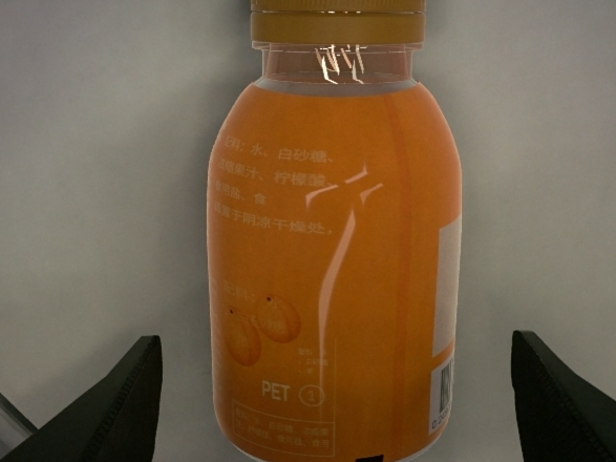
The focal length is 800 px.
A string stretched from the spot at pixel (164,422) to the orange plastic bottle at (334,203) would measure 0.14 m.
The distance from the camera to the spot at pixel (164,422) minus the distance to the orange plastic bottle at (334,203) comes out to 0.11 m.
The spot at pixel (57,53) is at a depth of 0.21 m.
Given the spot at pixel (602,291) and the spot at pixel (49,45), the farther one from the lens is the spot at pixel (602,291).
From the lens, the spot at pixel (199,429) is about 0.28 m away.
